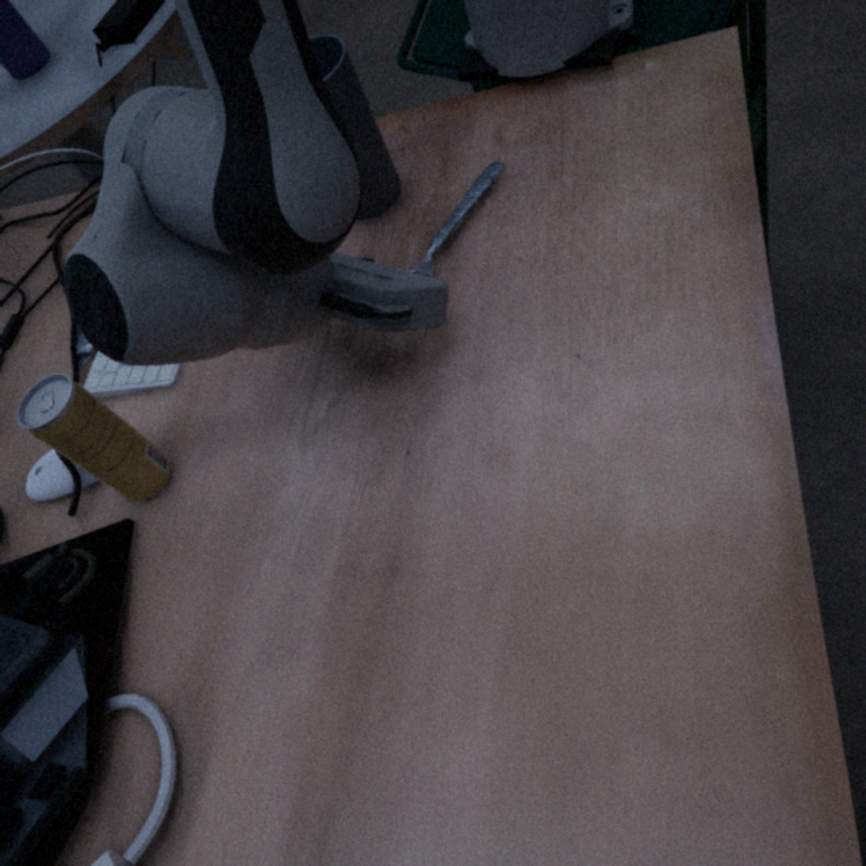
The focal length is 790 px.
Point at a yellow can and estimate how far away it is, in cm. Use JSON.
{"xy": [123, 447], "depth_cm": 67.0}
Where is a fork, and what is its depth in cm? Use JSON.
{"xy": [476, 191], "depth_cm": 76.7}
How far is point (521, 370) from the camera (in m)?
0.648
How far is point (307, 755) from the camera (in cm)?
54.1
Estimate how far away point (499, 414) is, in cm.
63.3
